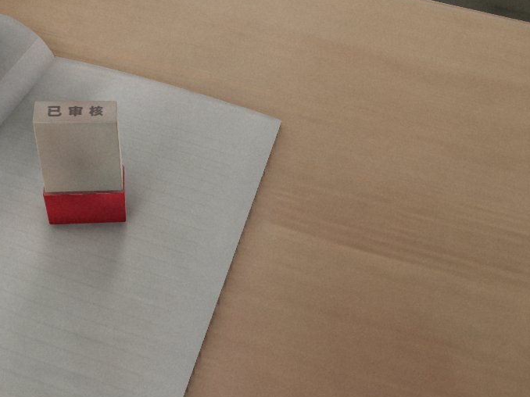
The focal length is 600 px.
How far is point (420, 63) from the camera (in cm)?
41.4
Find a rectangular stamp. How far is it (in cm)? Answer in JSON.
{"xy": [81, 180], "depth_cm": 27.2}
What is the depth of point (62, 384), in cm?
24.1
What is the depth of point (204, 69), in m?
0.386
